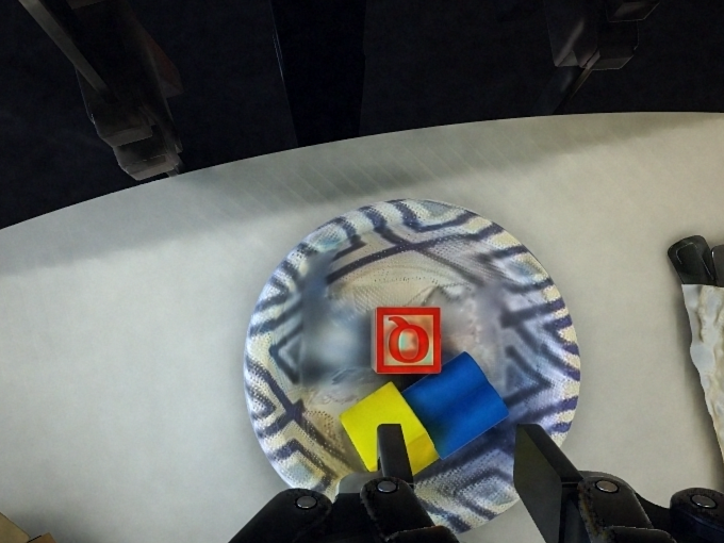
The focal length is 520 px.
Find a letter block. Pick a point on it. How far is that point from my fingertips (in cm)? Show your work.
Where the fingertips would meet: at (456, 449), depth ≈ 16.6 cm
Letter block: at (391, 352), depth ≈ 23.6 cm
Ahead = object depth - fingertip depth = 23.6 - 16.6 = 7.0 cm
Right of the fingertips ≈ -1.5 cm
Down from the fingertips ≈ -2.5 cm
Total distance = √(ahead² + right² + down²) = √(7.0² + (-1.5)² + (-2.5)²) = 7.6 cm
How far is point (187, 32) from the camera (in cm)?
103.5
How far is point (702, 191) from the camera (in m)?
0.277
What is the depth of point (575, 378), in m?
0.231
